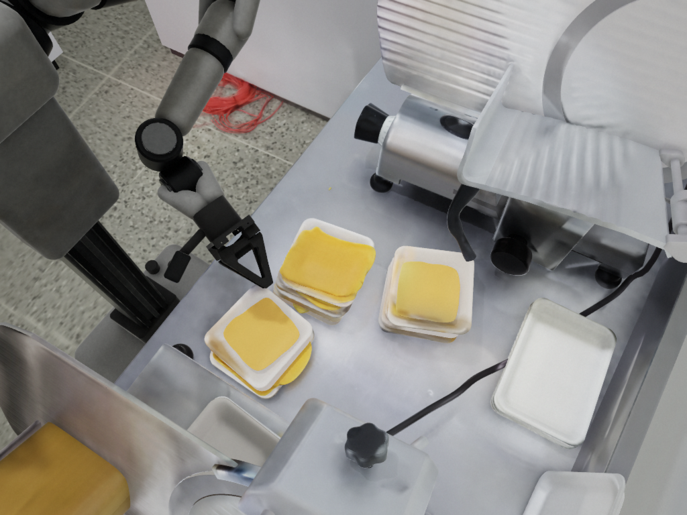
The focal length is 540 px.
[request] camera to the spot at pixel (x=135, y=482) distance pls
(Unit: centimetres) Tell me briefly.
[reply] Looks like 56.8 cm.
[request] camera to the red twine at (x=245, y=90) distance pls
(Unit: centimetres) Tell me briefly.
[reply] Looks like 219.8 cm.
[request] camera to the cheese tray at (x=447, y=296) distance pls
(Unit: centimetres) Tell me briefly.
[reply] Looks like 84.1 cm.
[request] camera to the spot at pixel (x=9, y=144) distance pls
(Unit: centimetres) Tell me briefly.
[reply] Looks like 70.7 cm.
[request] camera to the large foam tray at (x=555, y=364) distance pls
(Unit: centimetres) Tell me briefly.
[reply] Looks like 85.1 cm.
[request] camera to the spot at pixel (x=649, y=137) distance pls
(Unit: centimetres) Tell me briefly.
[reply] Looks like 81.0 cm.
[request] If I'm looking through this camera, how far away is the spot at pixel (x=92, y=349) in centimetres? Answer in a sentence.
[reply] Its depth is about 160.6 cm.
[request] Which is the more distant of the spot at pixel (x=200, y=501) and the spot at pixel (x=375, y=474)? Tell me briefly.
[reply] Probably the spot at pixel (x=200, y=501).
